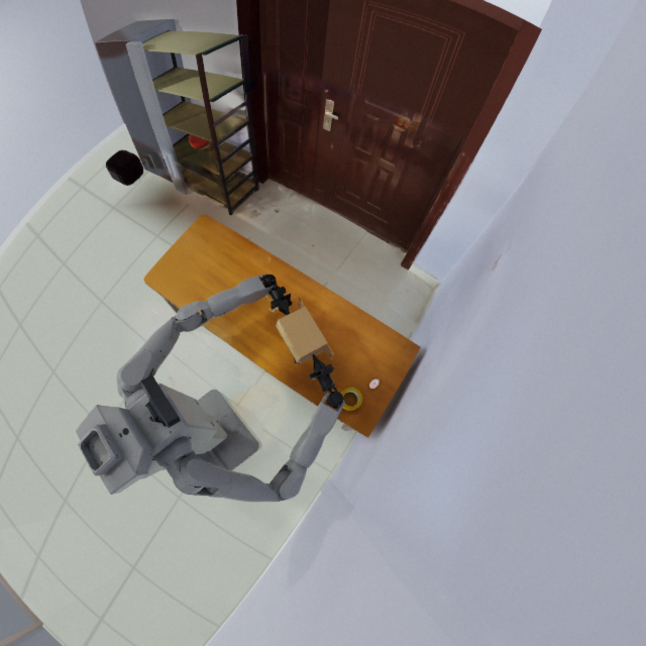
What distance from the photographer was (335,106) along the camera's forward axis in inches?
73.19

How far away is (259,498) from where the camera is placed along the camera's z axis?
109.8 centimetres

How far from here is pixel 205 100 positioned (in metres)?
1.607

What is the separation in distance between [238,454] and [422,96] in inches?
96.82

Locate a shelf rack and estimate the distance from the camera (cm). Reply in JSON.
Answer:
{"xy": [204, 174], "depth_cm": 234.8}

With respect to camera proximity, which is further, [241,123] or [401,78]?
[241,123]

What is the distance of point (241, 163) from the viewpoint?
2416 millimetres

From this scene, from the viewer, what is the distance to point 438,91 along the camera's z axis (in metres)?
1.397

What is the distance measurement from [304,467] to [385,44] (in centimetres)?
221.8

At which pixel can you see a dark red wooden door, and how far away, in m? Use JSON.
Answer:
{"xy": [524, 48], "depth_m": 0.815}

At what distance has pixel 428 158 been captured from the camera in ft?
6.073

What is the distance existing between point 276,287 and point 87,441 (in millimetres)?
1051

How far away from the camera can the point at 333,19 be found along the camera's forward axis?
1264mm

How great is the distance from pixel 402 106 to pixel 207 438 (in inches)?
84.42

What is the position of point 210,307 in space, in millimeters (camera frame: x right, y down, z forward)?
(-514, -71, 1391)

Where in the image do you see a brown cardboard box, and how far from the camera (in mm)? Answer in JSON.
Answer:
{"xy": [298, 325], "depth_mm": 1400}

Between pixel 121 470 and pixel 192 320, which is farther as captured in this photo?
pixel 192 320

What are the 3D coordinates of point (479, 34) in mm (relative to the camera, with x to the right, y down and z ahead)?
(776, -1425, 973)

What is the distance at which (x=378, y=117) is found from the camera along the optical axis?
1778mm

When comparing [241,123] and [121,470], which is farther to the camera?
[241,123]
